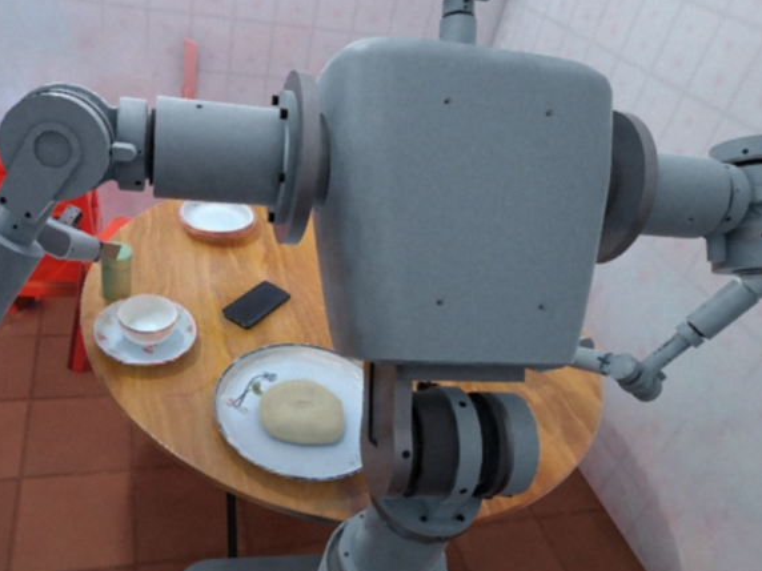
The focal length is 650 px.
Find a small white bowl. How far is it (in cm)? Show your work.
Location: (151, 329)
Edge pixels: (117, 320), (177, 320)
Apparent size = 177 - 117 = 60 px
True size ~ 12.0 cm
Distance = focal length * true size / apparent size = 650 * 12.0 / 60 = 130.0 cm
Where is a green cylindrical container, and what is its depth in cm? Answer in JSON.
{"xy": [109, 280], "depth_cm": 133.6}
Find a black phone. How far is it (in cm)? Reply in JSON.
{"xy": [240, 310], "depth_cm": 142.0}
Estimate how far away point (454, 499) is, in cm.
64.2
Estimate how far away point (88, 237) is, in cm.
111.0
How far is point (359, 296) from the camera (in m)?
0.59
